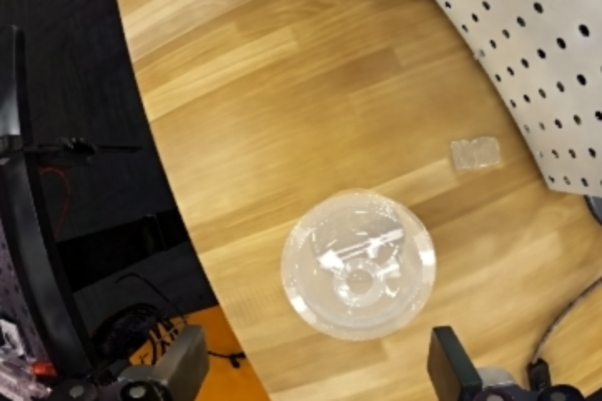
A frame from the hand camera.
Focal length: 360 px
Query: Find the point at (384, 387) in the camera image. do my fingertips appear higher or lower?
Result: higher
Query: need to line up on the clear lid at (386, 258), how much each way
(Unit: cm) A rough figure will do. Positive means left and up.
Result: -4, +1
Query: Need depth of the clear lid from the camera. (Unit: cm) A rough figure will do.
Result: 19
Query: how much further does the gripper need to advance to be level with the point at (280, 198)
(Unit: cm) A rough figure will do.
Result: 18
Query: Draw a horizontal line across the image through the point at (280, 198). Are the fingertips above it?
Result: no
